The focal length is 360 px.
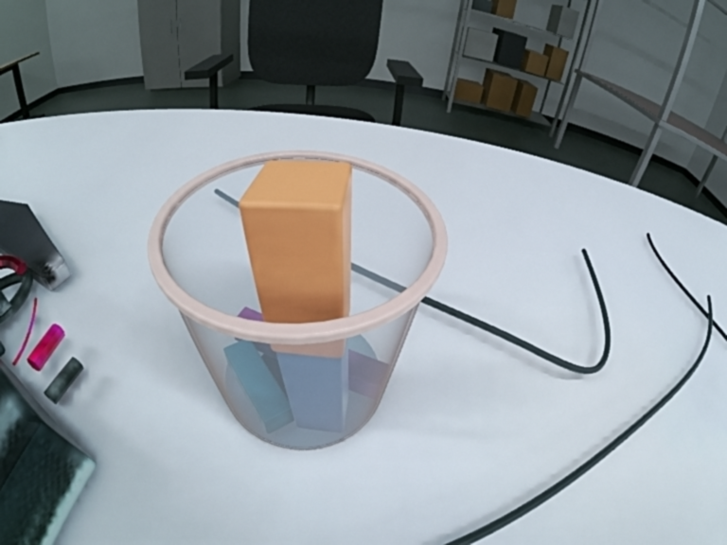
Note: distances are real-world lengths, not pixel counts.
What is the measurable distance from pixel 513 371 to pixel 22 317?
35.2cm

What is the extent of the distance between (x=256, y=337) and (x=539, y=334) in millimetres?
212

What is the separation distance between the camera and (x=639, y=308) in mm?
263

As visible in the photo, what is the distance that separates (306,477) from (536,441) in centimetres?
12.6

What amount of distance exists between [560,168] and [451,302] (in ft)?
1.18

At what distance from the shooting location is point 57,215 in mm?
276

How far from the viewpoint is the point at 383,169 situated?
0.15 m

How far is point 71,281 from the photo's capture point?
219 millimetres

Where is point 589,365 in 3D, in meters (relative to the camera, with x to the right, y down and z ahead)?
(0.158, 0.065, 0.215)

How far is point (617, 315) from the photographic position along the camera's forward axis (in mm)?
254

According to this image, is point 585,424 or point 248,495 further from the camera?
point 585,424

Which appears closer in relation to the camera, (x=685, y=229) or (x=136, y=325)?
(x=136, y=325)

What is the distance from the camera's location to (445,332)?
0.23 m

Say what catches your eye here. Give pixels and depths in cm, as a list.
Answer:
- orange toy block (315, 251): 9.1 cm

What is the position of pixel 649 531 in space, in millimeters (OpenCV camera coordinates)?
(166, 150, 126)

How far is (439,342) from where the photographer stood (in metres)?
0.22

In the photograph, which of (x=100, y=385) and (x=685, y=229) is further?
(x=685, y=229)

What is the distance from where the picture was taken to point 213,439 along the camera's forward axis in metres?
0.16
